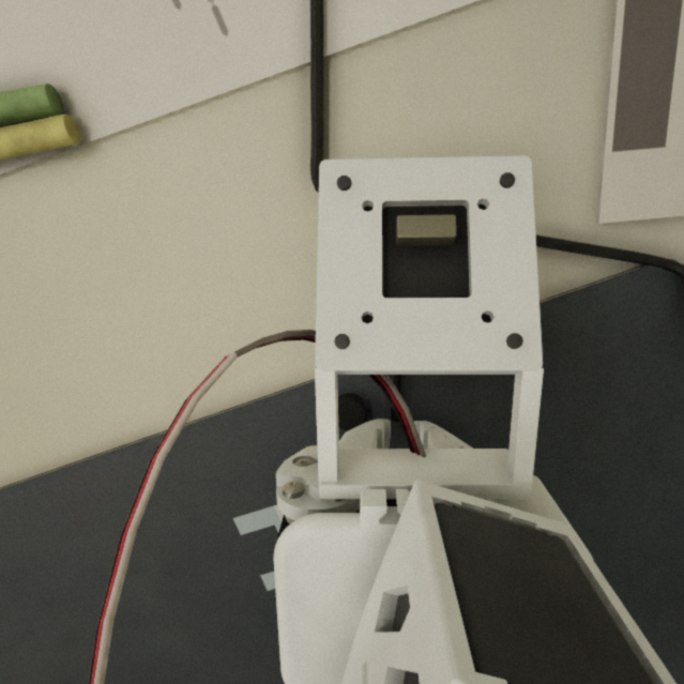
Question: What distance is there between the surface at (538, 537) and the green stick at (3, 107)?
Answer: ~20.3 cm

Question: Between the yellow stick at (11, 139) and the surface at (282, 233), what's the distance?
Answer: ~9.4 cm

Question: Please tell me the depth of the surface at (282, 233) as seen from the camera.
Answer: ~18.7 cm

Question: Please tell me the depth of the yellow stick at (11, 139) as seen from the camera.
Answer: ~16.8 cm

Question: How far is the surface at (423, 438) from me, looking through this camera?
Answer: ~17.1 cm

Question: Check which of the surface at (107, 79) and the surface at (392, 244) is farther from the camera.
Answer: the surface at (107, 79)

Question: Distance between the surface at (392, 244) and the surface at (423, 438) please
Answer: ~9.2 cm

